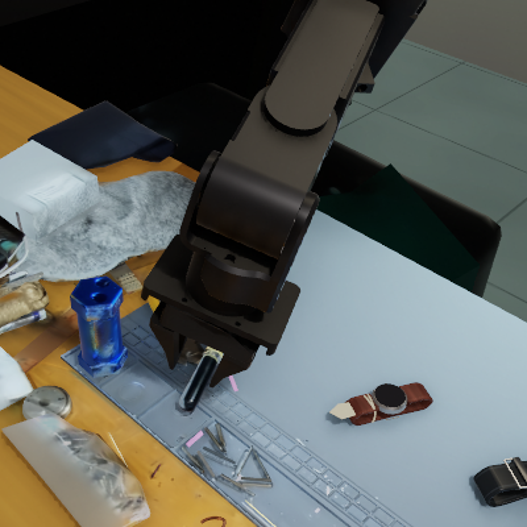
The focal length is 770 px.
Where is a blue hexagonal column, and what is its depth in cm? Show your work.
Position in the image: (107, 355)
Opposite edges: (79, 329), (121, 324)
Span in the image = sqrt((121 - 79)^2 + (329 - 324)^2) = 42 px
True span: about 3.3 cm
Depth = focal length * true span / span in the image = 770 * 3.3 / 42 = 60.5 cm
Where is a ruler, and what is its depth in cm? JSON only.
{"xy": [36, 351], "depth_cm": 65.4}
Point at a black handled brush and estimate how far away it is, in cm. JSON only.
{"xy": [200, 378], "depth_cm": 61.7}
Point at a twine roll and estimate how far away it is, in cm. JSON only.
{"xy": [20, 298], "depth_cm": 67.1}
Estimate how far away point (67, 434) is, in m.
0.573
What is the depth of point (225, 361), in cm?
54.3
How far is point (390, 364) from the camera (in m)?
0.656
